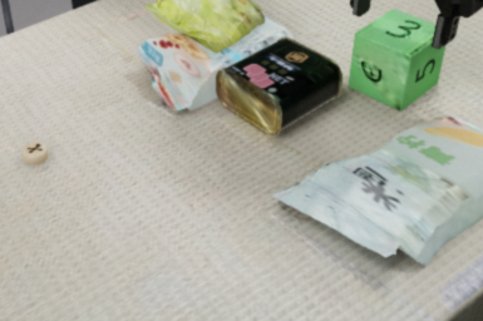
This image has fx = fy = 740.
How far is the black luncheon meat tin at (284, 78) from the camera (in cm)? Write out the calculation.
True size: about 11.1 cm
Edges: (232, 111), (324, 55)
Size in the image = sqrt((324 - 232)^2 + (111 - 55)^2) = 108 px
Depth = focal length * true size / size in the image = 740 * 11.1 / 108 = 76.1 cm
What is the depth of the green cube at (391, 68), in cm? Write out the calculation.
True size: about 9.8 cm
Edges: (380, 101), (412, 15)
Size in the image = sqrt((412 - 380)^2 + (101 - 15)^2) = 92 px
Depth = focal length * true size / size in the image = 740 * 9.8 / 92 = 78.8 cm
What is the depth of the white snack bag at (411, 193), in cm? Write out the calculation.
True size: about 10.8 cm
Edges: (383, 145), (442, 247)
Size in the image = sqrt((442 - 383)^2 + (247 - 145)^2) = 118 px
Depth = focal length * true size / size in the image = 740 * 10.8 / 118 = 67.7 cm
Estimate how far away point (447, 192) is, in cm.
62.7
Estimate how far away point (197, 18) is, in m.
0.806
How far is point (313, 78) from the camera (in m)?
0.737
